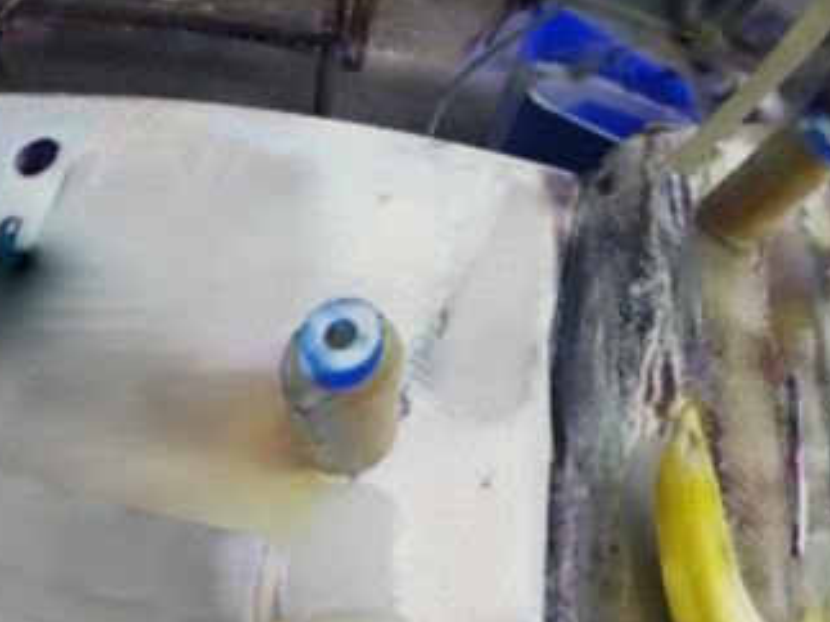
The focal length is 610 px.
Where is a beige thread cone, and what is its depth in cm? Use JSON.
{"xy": [355, 371], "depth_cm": 20.6}
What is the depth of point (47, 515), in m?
0.163
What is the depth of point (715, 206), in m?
0.396
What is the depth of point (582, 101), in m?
1.266
